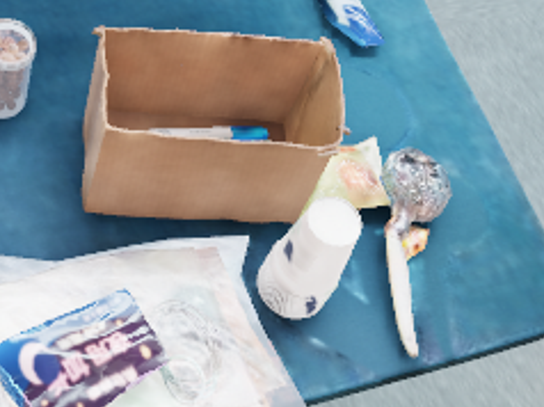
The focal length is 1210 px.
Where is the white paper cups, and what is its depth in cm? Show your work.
Pixel: (296, 261)
Edges: (283, 235), (340, 278)
Size in the image = √((340 − 283)² + (278 − 235)²) = 71 px
Physical size ≈ 7.0 cm
Distance from the camera = focal length × physical size ÷ size in the image = 1210 × 7.0 ÷ 71 = 119.3 cm
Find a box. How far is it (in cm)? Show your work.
Pixel: (266, 177)
Edges: (84, 119), (349, 133)
Size in the image = √((349 − 84)² + (133 − 119)²) = 265 px
Physical size ≈ 26.8 cm
Distance from the camera = focal length × physical size ÷ size in the image = 1210 × 26.8 ÷ 265 = 122.4 cm
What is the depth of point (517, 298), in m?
1.306
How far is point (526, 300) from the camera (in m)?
1.306
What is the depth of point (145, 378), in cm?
118.2
